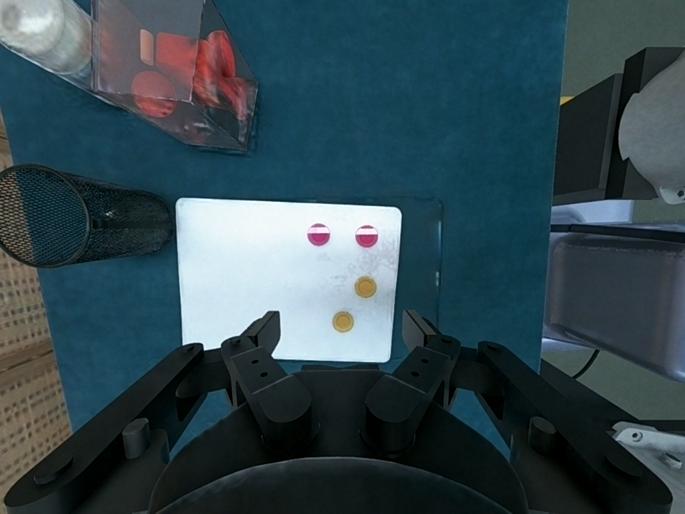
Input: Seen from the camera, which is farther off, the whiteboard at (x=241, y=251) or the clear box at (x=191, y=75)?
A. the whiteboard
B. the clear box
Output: A. the whiteboard
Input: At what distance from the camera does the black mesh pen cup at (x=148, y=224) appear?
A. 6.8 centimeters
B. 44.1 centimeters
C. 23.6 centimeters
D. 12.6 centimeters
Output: C. 23.6 centimeters
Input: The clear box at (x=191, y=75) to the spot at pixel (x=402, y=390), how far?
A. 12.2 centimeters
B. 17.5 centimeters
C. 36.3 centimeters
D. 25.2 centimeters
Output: D. 25.2 centimeters
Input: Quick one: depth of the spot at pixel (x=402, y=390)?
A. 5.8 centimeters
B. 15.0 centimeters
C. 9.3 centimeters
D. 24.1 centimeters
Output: A. 5.8 centimeters
